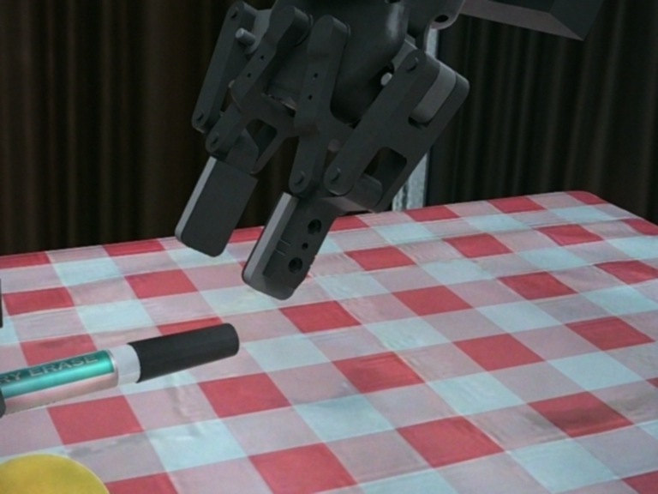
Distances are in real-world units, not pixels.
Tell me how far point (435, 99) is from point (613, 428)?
0.27 meters

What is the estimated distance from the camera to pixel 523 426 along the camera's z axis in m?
0.60

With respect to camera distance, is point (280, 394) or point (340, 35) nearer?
point (340, 35)

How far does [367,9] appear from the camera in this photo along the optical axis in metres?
0.43

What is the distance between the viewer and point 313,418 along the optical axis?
600 mm

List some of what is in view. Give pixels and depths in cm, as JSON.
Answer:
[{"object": "teal marker", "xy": [49, 375], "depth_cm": 42.1}, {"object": "black cylinder", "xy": [152, 351], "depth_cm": 44.4}]

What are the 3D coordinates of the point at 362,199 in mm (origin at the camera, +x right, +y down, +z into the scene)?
(12, -17, 417)

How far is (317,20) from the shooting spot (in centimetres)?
45.4

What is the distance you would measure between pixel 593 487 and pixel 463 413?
0.09 meters

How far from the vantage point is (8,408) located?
0.41m

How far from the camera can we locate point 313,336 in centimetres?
69.4

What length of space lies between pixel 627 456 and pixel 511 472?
64 mm

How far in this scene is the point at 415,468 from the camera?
0.56 meters

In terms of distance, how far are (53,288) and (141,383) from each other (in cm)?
14.8

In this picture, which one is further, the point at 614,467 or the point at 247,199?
the point at 614,467

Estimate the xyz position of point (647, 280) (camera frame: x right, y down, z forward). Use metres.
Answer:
(0.221, 0.024, 0.803)

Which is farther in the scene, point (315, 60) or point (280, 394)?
point (280, 394)

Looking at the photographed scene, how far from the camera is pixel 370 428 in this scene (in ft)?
1.94
